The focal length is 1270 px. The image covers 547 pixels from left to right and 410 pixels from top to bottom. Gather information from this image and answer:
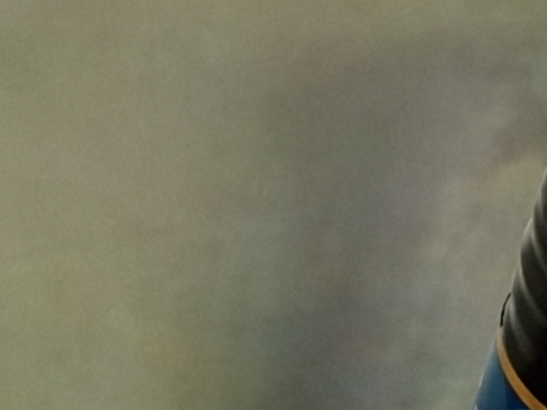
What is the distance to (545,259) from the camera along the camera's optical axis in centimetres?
25.9

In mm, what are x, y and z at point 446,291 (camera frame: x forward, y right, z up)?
(355, 47, -24)

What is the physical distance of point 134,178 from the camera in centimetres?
32.8

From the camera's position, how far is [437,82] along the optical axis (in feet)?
1.018

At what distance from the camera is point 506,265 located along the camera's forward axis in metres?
0.349

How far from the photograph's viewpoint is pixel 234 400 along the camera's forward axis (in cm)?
38.4

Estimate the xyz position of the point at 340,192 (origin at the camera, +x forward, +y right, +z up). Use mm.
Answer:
(332, 17, 3)

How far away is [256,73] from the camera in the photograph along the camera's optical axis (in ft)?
1.010

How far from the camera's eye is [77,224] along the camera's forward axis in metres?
0.338

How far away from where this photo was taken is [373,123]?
0.318 metres

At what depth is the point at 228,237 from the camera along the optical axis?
0.341 m

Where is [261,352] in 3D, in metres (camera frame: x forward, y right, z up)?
(0.370, -0.003, -0.043)
